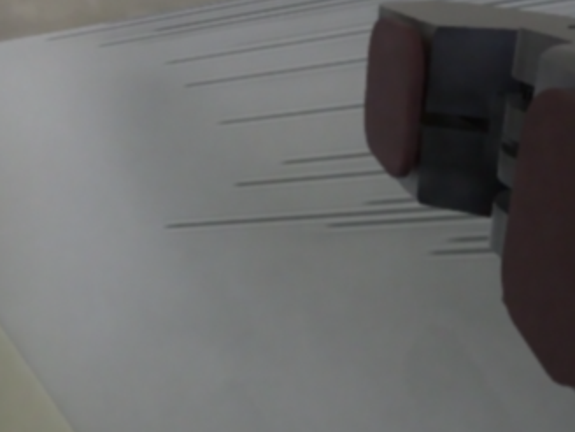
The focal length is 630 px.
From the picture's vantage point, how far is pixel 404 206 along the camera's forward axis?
0.244 m

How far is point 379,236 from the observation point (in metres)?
0.239

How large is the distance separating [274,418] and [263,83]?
5.74 inches

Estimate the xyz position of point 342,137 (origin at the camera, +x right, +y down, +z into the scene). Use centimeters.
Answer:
(2.1, -3.3, 26.4)

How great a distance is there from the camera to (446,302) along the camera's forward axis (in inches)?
8.79

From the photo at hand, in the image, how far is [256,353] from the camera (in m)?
0.225

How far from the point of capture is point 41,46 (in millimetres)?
336

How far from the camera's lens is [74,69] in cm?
32.0

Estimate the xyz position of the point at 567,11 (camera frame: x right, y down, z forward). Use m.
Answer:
(0.112, -0.085, 0.276)

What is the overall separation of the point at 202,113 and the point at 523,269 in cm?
22.1

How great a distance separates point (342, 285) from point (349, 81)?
3.74 inches

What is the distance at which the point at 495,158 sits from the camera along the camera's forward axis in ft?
0.379

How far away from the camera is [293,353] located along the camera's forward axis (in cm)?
22.3

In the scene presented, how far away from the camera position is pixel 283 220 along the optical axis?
0.250 meters

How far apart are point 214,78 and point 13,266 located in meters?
0.127

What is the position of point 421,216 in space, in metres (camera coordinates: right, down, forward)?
(0.046, -0.001, 0.240)
